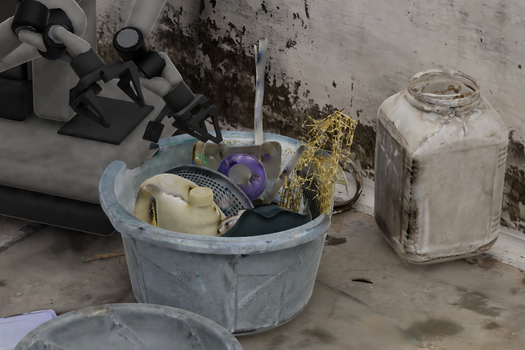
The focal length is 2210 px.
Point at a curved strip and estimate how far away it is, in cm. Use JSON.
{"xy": [350, 167], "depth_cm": 504.5}
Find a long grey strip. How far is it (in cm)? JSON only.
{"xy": [259, 137], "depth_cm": 465.6}
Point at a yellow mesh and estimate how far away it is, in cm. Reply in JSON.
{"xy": [326, 125], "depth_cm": 457.1}
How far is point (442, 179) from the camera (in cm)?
460.1
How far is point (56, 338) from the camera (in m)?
4.244
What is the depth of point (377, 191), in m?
4.769
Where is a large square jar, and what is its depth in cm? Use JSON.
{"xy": [458, 132], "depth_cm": 457.2}
